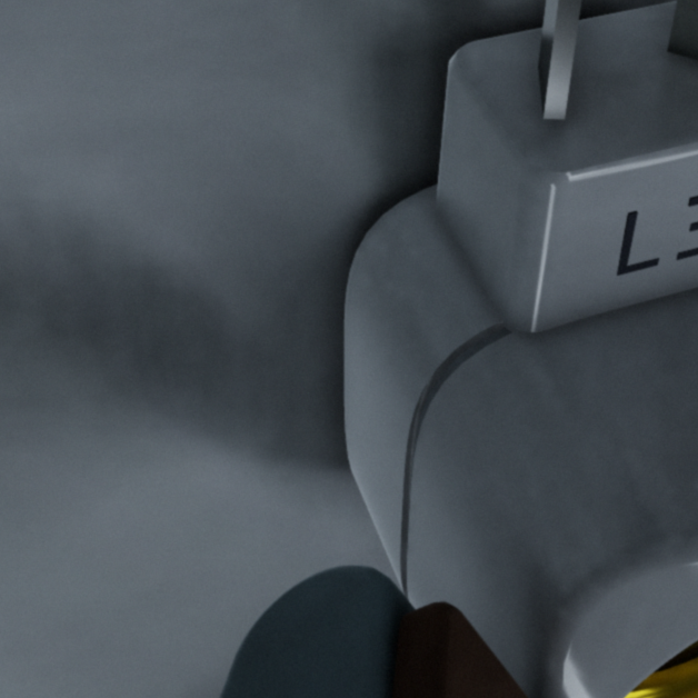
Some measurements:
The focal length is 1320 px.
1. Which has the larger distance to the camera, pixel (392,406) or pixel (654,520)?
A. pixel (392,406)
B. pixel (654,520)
A
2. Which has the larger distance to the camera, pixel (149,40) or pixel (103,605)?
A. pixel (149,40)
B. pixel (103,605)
B
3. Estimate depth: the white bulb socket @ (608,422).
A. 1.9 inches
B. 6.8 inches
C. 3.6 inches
C
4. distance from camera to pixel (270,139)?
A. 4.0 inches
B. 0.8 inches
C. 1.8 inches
A
